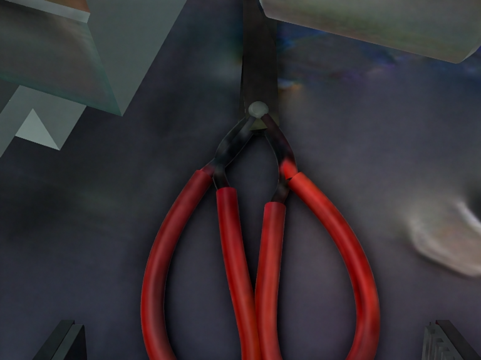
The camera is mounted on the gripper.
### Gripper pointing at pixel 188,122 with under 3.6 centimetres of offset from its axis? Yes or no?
No

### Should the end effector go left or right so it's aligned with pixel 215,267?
Relative to the end effector, pixel 215,267 falls on the left.

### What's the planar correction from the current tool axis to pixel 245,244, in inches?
The in-plane displacement from the gripper axis to pixel 245,244 amounts to 0.1 inches left and 0.5 inches up.

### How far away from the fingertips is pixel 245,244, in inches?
Measured at the fingertips, my distance to pixel 245,244 is 1.7 inches.

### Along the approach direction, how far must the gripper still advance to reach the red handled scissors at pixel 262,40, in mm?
Along the gripper's pointing direction, the red handled scissors at pixel 262,40 lies ahead of the fingertips by 93 millimetres.

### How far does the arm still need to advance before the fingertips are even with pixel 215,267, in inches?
Along the tool axis, pixel 215,267 sits beyond the tool tip by 1.4 inches.

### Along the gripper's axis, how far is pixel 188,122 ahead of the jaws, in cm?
Along the tool axis, pixel 188,122 sits beyond the tool tip by 7.4 centimetres.

